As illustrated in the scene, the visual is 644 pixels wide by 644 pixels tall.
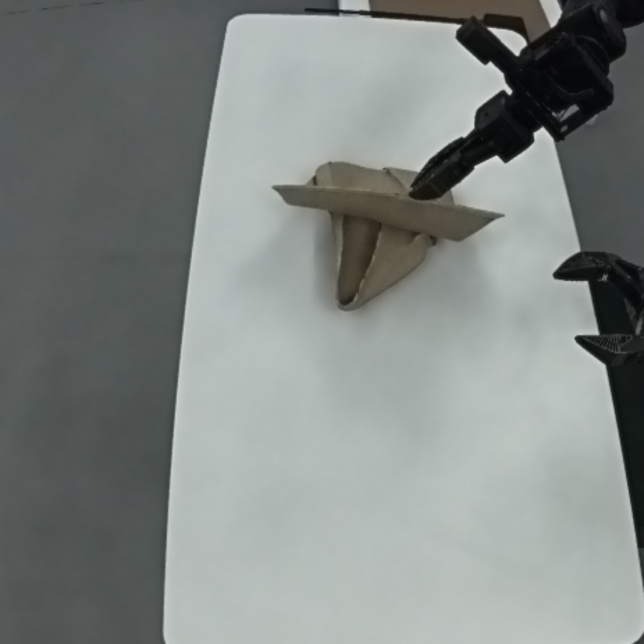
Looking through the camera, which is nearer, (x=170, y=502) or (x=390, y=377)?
(x=170, y=502)

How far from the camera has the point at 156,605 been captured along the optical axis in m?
1.56

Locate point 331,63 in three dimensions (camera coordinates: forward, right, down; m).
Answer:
(1.332, 0.012, -0.485)

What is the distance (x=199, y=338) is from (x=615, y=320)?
1.04 m

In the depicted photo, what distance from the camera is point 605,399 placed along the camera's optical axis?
3.206 feet

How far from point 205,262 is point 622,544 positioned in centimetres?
70.3

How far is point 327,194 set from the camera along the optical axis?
994 mm

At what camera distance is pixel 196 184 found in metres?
2.21

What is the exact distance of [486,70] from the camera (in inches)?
53.01

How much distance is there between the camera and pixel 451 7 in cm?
258.2

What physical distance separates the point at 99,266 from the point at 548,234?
134.7 cm

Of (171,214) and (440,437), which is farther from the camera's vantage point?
(171,214)

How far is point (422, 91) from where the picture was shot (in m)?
1.30

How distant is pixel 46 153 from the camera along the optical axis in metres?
2.28

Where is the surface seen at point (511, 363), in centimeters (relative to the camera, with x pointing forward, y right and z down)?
(100.3, 26.2, 5.6)

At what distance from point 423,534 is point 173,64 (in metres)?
2.13
